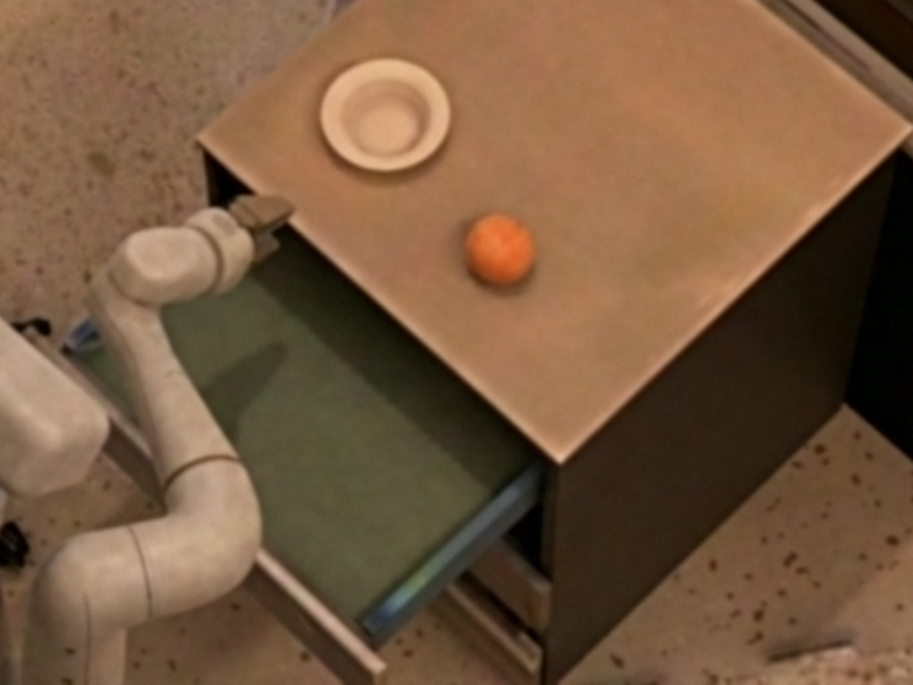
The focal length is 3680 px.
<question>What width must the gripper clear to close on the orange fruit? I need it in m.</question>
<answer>0.08 m</answer>
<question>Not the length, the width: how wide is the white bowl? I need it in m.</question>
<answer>0.16 m</answer>
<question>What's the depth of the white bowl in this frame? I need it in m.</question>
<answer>4.50 m</answer>
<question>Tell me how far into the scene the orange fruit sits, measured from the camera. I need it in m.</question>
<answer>4.33 m</answer>
